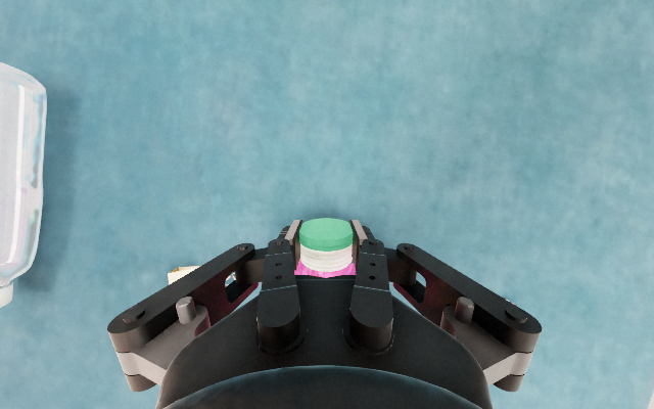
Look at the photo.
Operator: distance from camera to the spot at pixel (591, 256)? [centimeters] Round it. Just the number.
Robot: 18
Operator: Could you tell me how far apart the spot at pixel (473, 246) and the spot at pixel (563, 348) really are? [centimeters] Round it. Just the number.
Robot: 13
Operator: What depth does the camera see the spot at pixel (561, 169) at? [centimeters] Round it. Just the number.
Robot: 17
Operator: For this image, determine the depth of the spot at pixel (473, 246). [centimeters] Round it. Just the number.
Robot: 18
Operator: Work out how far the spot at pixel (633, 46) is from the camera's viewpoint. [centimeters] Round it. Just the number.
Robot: 17
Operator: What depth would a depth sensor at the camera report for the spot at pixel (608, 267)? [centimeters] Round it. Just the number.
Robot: 18
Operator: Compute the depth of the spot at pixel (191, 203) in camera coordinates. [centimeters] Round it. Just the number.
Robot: 17
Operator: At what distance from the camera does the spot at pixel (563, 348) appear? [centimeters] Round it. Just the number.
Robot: 18
